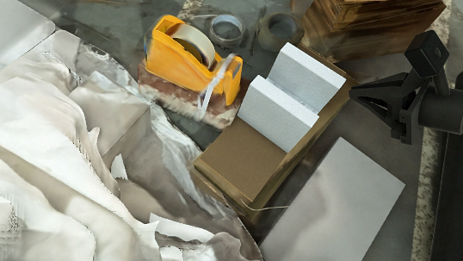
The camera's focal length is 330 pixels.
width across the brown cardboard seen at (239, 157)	0.13 m
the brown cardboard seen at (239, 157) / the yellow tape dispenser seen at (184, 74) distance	0.19 m
